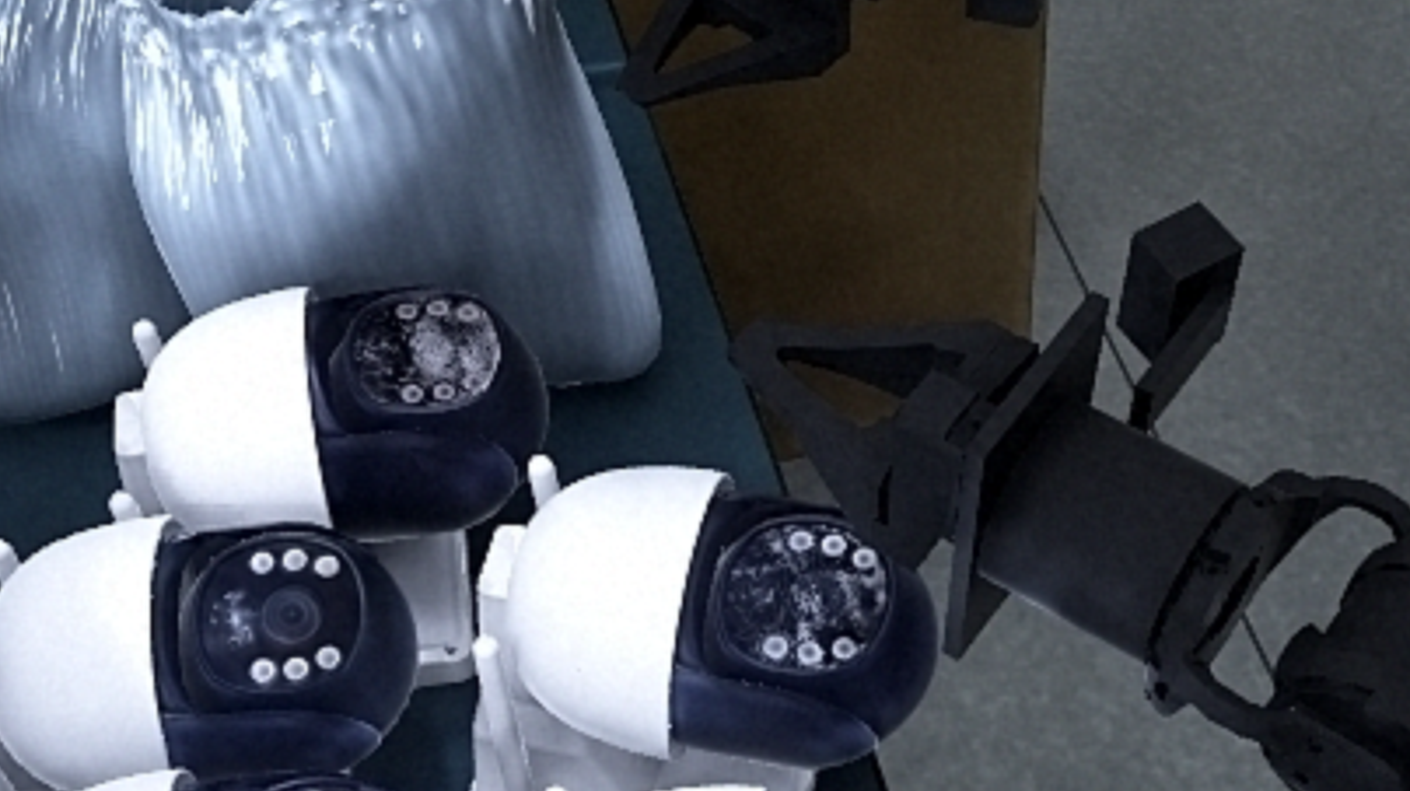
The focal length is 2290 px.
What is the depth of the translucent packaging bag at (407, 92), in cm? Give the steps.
Physical span ≈ 19.3 cm
Endpoints: (129, 169), (570, 48)
Apparent span = sqrt((570 - 129)^2 + (169 - 48)^2) = 457 px
Distance from the camera = focal length * physical span / apparent span = 2290 * 19.3 / 457 = 96.7 cm
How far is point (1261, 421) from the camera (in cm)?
208.0
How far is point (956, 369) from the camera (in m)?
0.653
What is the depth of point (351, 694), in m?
0.877
